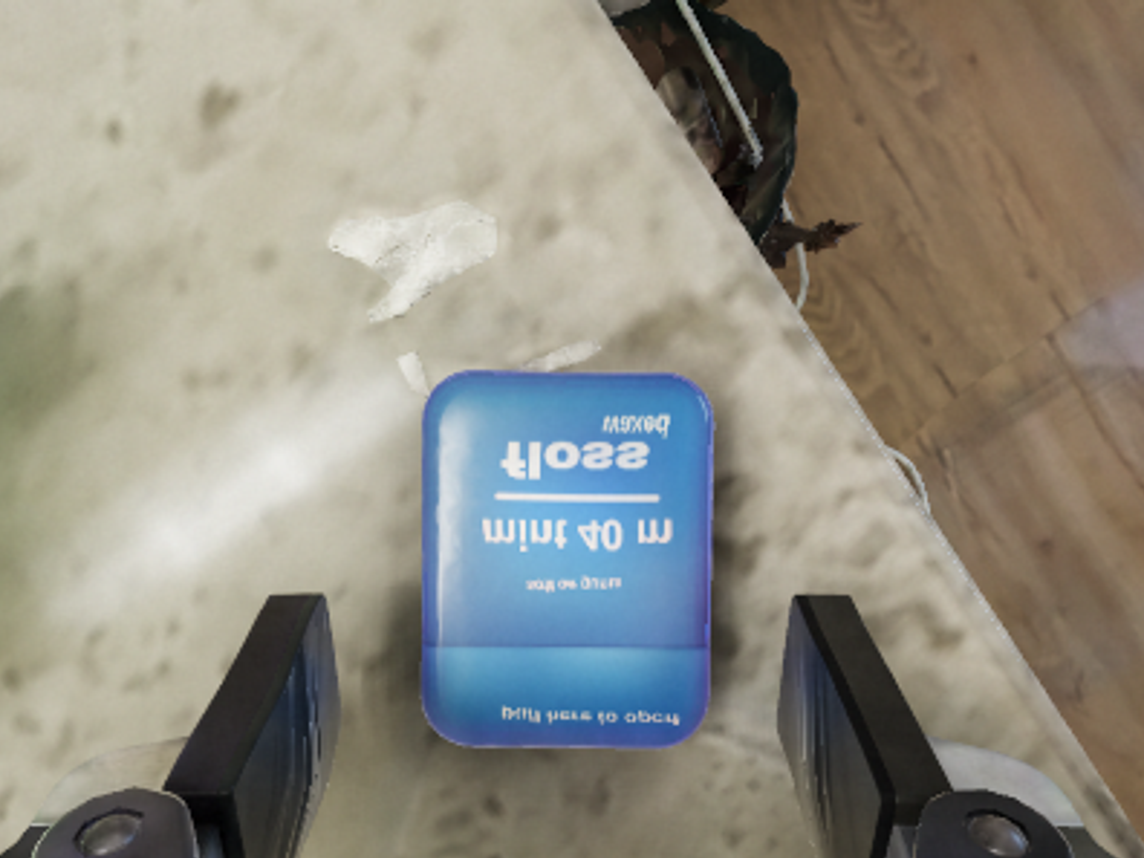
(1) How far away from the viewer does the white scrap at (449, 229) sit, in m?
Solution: 0.136 m
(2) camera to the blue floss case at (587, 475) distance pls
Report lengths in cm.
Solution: 12.3 cm
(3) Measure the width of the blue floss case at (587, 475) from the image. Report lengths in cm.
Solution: 3.9 cm
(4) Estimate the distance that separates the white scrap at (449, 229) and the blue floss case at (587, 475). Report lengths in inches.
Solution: 1.7 in
